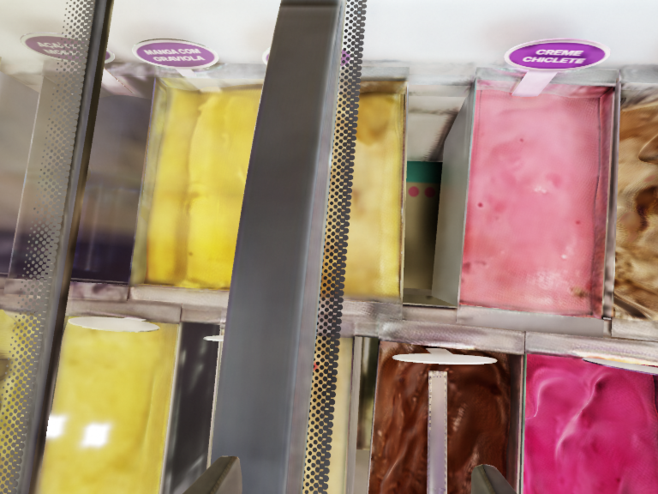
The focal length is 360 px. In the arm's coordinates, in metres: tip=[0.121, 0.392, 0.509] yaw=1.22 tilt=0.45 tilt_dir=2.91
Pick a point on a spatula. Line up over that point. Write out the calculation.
Spatula: pixel (436, 396)
Where the gripper would land: (377, 311)
Error right in the image ≈ 0.056 m
Error up in the image ≈ -0.049 m
Image right, in the arm's axes = (cos(yaw), sin(yaw)) = (cos(1.22), sin(1.22)) = (0.344, 0.939)
Image up, in the arm's axes = (-sin(yaw), cos(yaw)) = (-0.939, 0.344)
Move = error right × image right + error up × image up = 0.056 × (0.344, 0.939) + (-0.049) × (-0.939, 0.344) = (0.065, 0.036) m
Goal = tip + move = (0.121, 0.392) + (0.065, 0.036) = (0.186, 0.428) m
Length of the move = √(0.065² + 0.036²) = 0.074 m
Already lined up (within 0.02 m)? 0.074 ≥ 0.02, so no
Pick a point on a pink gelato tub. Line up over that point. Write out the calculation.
Pink gelato tub: pixel (557, 134)
Where the gripper would land: (377, 311)
Error right in the image ≈ 0.157 m
Error up in the image ≈ 0.186 m
Image right, in the arm's axes = (cos(yaw), sin(yaw)) = (cos(1.22), sin(1.22)) = (0.344, 0.939)
Image up, in the arm's axes = (-sin(yaw), cos(yaw)) = (-0.939, 0.344)
Move = error right × image right + error up × image up = 0.157 × (0.344, 0.939) + 0.186 × (-0.939, 0.344) = (-0.121, 0.211) m
Goal = tip + move = (0.121, 0.392) + (-0.121, 0.211) = (0.000, 0.603) m
Length of the move = √((-0.121)² + 0.211²) = 0.243 m
Already lined up (within 0.02 m)? 0.243 ≥ 0.02, so no
